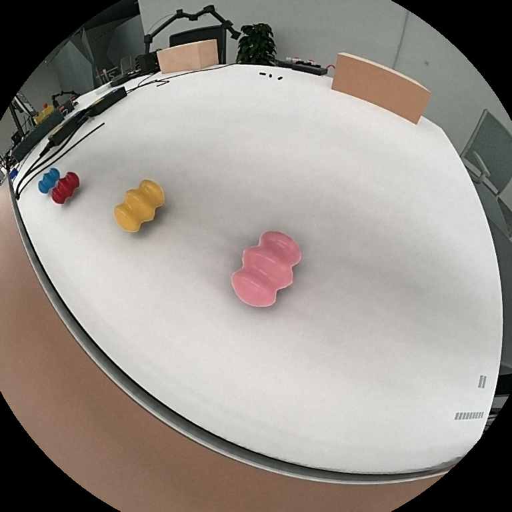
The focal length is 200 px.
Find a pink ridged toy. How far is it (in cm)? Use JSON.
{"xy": [277, 252], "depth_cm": 8.6}
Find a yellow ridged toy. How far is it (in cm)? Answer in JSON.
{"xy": [137, 210], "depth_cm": 10.4}
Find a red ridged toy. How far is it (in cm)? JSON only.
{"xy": [68, 184], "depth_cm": 12.9}
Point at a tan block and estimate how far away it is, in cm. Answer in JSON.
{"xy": [175, 60], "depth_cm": 34.7}
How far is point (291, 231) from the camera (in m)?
0.120
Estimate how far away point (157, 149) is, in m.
0.167
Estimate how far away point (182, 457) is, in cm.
5.5
